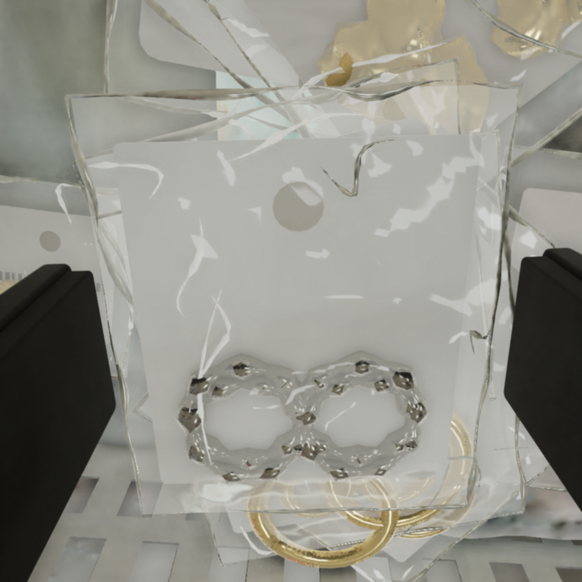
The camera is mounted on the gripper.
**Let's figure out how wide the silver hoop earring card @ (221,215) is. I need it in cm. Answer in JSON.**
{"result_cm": 5.7}

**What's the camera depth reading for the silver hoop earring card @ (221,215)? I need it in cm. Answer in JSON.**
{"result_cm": 7.3}

